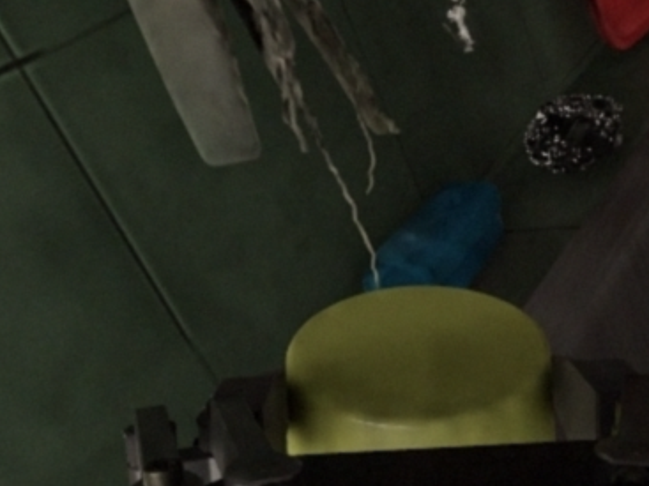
Q1. Quick one: depth of pixel (451, 341)? Use millimetres.
A1. About 206 mm.

Q2. If I'm looking through this camera, how far away is pixel (577, 156)? Use millimetres.
A2. About 543 mm.

Q3. What's the distance from my viewpoint to pixel (589, 432)? Use millimetres.
A3. About 168 mm.

